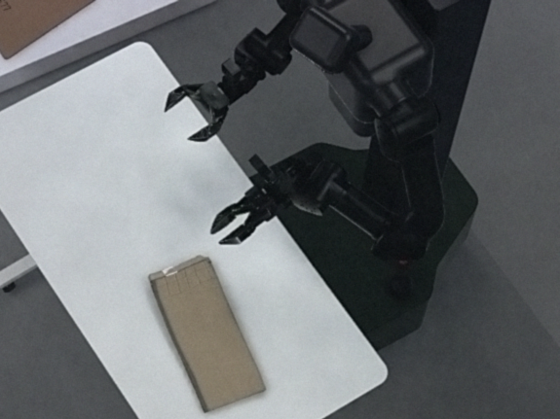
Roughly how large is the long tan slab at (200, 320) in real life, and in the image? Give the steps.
Physical span ≈ 39.2 cm
Opposite edges: (177, 265), (235, 401)
Span in pixels = sqrt((235 - 177)^2 + (401 - 265)^2) = 148 px
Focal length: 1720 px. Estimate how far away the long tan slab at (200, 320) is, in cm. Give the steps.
Distance from the camera = focal length * physical span / span in pixels = 1720 * 39.2 / 148 = 455.6 cm
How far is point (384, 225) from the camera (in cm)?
417.6
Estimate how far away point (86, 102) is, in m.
4.637
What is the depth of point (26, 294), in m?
5.262
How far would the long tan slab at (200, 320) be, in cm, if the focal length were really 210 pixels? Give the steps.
Distance from the camera = focal length * physical span / span in pixels = 210 * 39.2 / 148 = 55.6 cm
